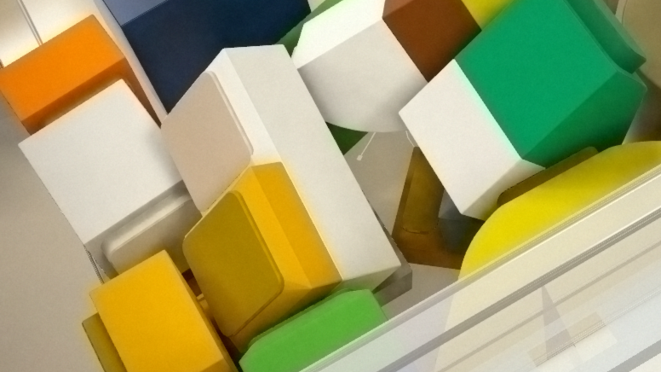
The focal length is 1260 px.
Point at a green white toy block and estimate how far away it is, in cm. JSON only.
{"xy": [486, 116], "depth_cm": 28.7}
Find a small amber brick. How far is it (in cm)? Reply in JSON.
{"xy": [148, 346], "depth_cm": 27.3}
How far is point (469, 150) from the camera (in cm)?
28.7
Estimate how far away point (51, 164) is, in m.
0.324
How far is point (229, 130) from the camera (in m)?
0.296
